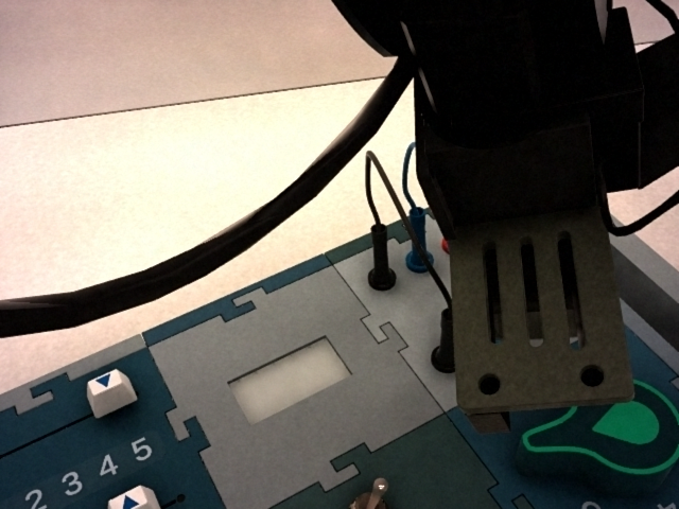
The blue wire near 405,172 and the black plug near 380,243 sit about 0.04 metres from each other.
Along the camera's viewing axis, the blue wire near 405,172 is 0.34 metres out.
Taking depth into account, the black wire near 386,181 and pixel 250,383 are 0.11 metres apart.
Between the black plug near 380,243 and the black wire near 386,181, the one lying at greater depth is the black plug.
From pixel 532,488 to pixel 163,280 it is 0.22 metres.
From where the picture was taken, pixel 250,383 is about 0.34 metres away.
